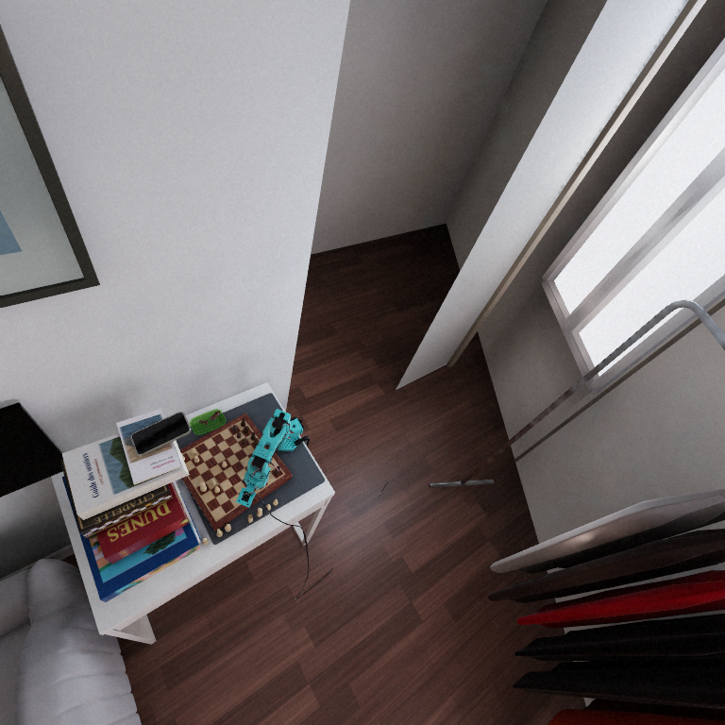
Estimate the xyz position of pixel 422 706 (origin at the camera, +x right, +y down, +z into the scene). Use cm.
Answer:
(25.1, 144.3, 172.0)

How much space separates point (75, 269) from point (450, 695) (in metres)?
2.101

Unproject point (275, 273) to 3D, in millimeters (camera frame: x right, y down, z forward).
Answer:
(-247, -252, 1160)

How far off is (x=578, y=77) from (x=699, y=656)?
1.634m

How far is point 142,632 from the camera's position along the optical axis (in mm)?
1454

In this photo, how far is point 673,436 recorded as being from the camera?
5.124 ft

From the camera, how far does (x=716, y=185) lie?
147.2 cm

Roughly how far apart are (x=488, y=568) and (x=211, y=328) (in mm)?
1839

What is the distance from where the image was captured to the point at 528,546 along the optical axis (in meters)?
2.232

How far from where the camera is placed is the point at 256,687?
163.6 cm

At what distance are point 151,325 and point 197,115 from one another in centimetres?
52.5

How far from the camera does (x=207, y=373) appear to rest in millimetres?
1337

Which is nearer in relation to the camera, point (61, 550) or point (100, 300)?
point (100, 300)

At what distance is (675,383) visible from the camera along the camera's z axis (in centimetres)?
157.2

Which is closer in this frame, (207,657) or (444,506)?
(207,657)

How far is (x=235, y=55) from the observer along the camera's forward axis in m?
0.694

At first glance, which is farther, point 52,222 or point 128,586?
point 128,586
